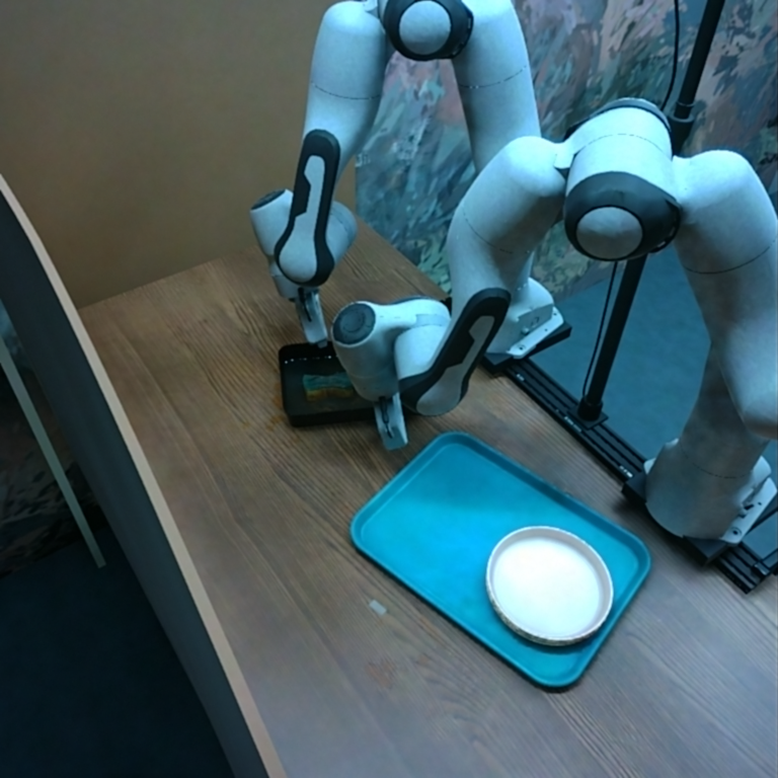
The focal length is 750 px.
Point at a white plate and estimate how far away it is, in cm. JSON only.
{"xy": [547, 596], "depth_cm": 111.9}
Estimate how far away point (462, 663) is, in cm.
106.6
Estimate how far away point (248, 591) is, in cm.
113.5
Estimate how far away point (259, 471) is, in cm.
129.1
